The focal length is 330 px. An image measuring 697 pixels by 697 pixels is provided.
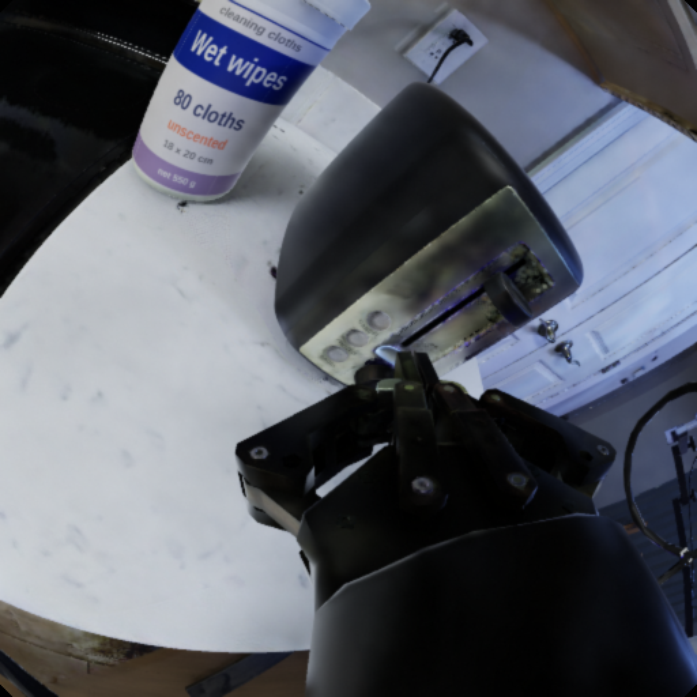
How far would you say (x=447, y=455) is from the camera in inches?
3.70

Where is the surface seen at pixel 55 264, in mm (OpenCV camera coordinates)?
(-182, -52, 146)

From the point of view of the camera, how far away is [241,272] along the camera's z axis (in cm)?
24.7

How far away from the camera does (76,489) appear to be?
0.111 metres

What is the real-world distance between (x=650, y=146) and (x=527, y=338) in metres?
0.645

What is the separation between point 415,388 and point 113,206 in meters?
0.245

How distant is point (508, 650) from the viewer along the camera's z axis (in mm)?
23

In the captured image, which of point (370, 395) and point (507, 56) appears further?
point (507, 56)

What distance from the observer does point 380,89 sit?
43.2 cm

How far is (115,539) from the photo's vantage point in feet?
0.368

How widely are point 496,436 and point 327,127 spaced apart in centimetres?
55.4

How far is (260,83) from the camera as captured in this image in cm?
16.9

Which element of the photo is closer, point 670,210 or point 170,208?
point 170,208

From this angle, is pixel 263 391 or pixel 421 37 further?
pixel 421 37

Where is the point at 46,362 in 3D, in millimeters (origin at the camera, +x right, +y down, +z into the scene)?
(-159, 8, 125)

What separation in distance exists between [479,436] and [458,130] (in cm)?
13.6

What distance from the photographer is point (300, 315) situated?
209mm
